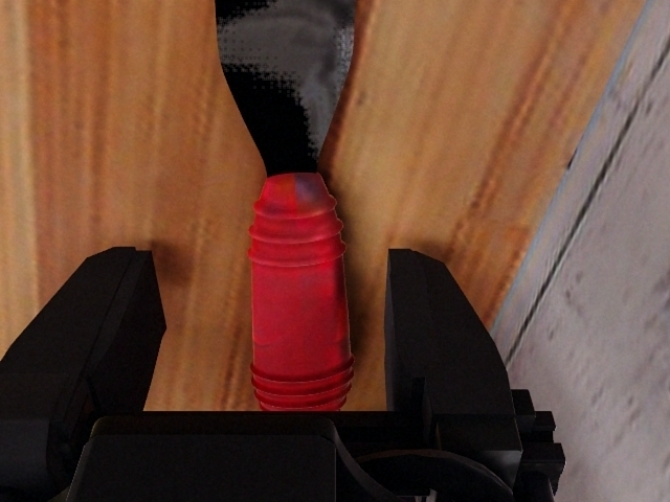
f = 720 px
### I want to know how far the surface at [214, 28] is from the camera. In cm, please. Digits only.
13.0

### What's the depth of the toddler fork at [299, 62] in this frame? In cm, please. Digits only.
13.2

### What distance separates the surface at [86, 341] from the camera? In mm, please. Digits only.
122

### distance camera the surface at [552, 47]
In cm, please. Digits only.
13.6

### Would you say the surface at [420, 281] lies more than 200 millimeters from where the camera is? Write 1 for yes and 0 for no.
0

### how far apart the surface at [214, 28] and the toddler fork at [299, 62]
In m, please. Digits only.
0.016

